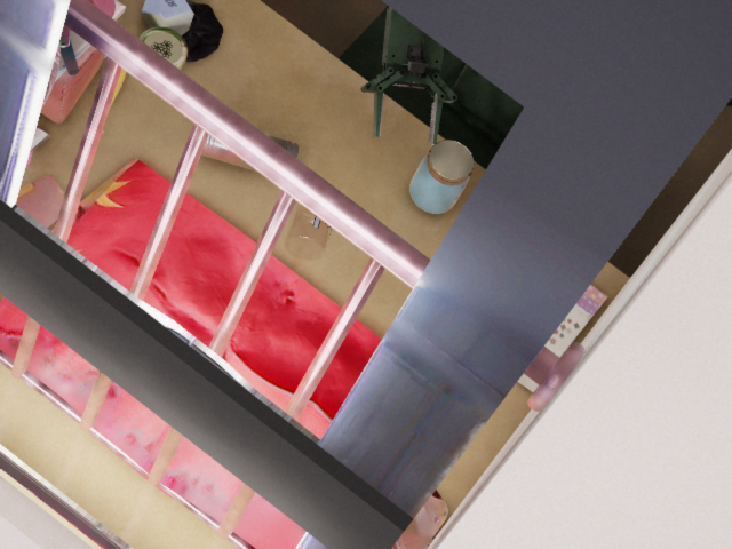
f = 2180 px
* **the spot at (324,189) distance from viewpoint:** 2.53 m
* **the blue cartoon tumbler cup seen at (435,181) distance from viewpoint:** 3.58 m
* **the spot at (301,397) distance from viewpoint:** 2.86 m
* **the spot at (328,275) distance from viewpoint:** 3.55 m
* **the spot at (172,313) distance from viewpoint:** 3.40 m
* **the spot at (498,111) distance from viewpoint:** 3.95 m
